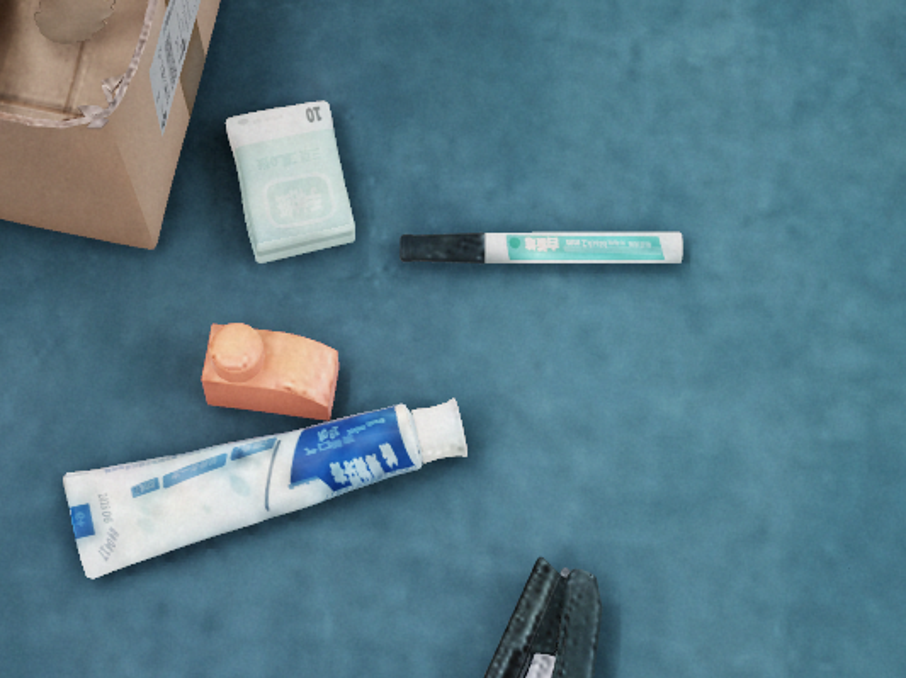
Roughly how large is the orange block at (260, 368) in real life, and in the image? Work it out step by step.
Actual size ≈ 6.6 cm
Opposite edges: (205, 361), (336, 379)
Apparent size = √((336 - 205)² + (379 - 361)²) = 132 px
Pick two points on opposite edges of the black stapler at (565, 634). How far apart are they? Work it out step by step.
Actual size ≈ 4.5 cm
Opposite edges: (510, 616), (597, 646)
Apparent size = √((597 - 510)² + (646 - 616)²) = 92 px
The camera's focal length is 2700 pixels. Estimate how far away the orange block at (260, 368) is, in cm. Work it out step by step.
Distance = focal length · actual size / apparent size = 2700 · 6.6 / 132 = 135.0 cm
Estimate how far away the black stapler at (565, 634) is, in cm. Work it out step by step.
Distance = focal length · actual size / apparent size = 2700 · 4.5 / 92 = 132.1 cm
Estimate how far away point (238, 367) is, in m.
1.320
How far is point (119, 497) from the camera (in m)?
1.335
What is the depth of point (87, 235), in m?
1.394
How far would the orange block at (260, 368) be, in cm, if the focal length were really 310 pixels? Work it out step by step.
Distance = focal length · actual size / apparent size = 310 · 6.6 / 132 = 15.5 cm
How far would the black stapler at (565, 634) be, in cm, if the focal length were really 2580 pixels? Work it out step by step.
Distance = focal length · actual size / apparent size = 2580 · 4.5 / 92 = 126.2 cm
